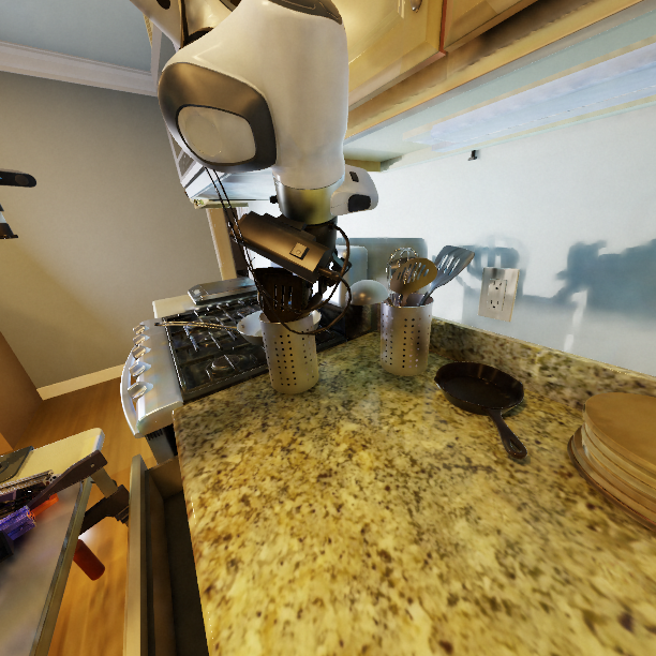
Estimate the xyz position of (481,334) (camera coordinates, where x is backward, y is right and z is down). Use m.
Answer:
(-0.574, 0.359, 0.017)

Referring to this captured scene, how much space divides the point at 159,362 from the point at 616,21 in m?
0.940

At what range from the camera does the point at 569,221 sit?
0.420 metres

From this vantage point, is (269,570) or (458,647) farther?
(269,570)

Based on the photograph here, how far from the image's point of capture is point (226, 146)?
237 mm

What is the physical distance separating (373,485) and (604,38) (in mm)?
547

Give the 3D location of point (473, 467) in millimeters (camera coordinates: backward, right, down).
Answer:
(-380, 223, 214)

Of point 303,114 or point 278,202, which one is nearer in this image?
point 303,114

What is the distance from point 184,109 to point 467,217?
1.811 ft

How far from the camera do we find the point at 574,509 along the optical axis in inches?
12.51

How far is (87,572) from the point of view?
0.448 m

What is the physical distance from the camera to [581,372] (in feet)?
1.461

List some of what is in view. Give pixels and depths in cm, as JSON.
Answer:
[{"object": "silver ladle", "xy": [369, 293], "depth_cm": 48.9}, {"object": "black cast iron skillet", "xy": [495, 398], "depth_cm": 50.8}, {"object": "silver utensil holder", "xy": [414, 369], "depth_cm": 59.6}]

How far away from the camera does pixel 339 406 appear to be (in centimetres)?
52.8

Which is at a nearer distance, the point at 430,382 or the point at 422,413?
the point at 422,413

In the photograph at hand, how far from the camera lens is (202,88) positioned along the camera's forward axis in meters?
0.207

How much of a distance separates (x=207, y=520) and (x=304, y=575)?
0.151 m

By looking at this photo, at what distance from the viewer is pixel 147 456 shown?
5.163ft
